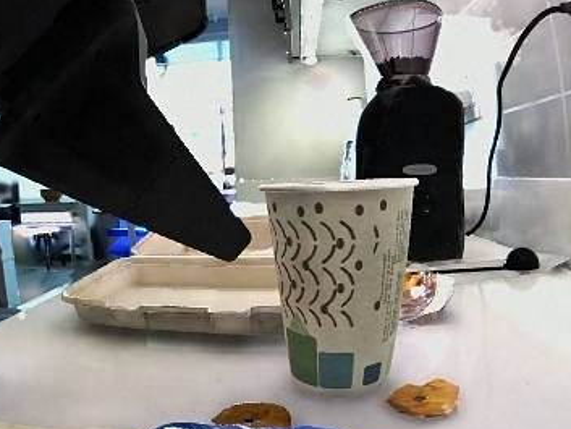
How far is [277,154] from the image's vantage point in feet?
6.152

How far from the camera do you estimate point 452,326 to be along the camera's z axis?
314 mm

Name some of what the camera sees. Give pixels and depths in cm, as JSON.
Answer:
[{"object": "white patterned paper cup", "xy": [335, 347], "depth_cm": 21.3}, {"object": "black coffee scoop", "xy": [516, 263], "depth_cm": 44.7}]

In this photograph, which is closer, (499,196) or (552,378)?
(552,378)

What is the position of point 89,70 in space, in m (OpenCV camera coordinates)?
(-0.053, -0.039, 0.103)

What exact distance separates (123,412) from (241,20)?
6.242 feet

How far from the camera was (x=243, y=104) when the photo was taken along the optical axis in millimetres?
1858

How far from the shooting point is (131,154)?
0.116 metres

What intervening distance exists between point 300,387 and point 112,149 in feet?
0.574

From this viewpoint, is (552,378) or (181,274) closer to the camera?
(552,378)

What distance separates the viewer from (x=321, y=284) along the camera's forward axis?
0.684 ft

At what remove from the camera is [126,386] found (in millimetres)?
231

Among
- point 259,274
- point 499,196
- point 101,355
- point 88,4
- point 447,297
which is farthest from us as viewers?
point 499,196

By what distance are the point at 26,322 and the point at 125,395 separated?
17.6 centimetres

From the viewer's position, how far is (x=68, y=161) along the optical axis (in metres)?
0.107

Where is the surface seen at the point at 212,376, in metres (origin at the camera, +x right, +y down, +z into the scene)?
(-0.043, 0.100, 0.251)

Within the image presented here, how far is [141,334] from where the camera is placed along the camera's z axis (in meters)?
0.320

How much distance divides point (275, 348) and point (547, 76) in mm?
473
